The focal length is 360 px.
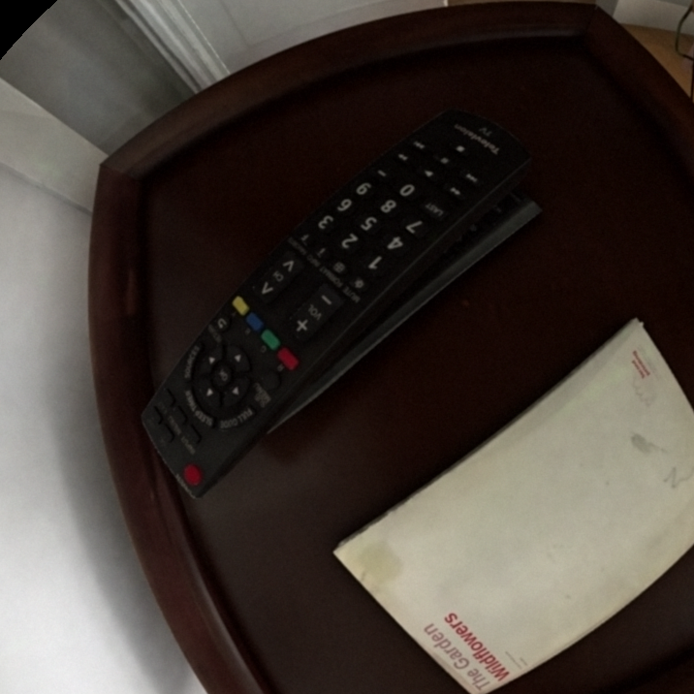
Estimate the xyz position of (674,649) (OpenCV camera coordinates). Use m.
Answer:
(0.193, 0.182, 0.093)

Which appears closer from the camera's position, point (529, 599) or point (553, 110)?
point (529, 599)

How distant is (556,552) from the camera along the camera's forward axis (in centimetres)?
12.7

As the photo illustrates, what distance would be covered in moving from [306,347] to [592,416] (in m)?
0.13

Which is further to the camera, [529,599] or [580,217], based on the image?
[580,217]

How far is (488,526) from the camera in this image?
13.8 cm

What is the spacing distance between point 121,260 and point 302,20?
1293 mm

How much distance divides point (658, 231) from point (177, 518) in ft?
1.06

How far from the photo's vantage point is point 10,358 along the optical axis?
0.22 metres

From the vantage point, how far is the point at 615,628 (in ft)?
0.37

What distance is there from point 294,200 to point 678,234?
0.744ft

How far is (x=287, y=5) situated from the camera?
83.6 cm

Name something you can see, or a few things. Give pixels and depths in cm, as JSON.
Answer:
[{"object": "white booklet", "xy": [493, 569], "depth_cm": 13.3}, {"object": "black remote control", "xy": [352, 272], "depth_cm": 13.3}]

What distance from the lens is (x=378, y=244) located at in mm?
133

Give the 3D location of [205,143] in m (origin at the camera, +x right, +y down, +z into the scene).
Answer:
(-0.111, -0.154, 0.234)

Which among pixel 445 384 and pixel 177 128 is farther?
pixel 177 128

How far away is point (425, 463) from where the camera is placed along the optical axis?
0.16 meters

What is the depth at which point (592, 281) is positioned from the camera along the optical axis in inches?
5.92
